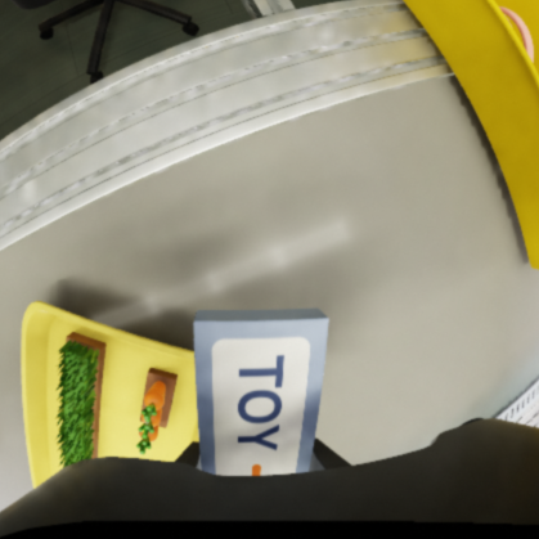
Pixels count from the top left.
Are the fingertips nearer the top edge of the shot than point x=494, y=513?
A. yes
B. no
A
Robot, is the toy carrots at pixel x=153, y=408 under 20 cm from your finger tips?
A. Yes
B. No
A
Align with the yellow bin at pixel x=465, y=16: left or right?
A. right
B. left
A
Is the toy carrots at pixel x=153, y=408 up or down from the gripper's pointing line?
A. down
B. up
A
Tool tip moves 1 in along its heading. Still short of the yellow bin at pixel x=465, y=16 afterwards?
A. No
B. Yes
B
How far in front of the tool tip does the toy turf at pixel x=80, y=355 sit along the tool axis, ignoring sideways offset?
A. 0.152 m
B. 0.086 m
B
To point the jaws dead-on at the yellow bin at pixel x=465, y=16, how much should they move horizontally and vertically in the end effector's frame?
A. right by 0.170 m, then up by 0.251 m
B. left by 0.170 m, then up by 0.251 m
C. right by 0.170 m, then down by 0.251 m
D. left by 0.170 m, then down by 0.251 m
A
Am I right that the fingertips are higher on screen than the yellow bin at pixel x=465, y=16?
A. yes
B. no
B
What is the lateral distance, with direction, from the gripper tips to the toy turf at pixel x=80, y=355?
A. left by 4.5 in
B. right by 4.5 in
A
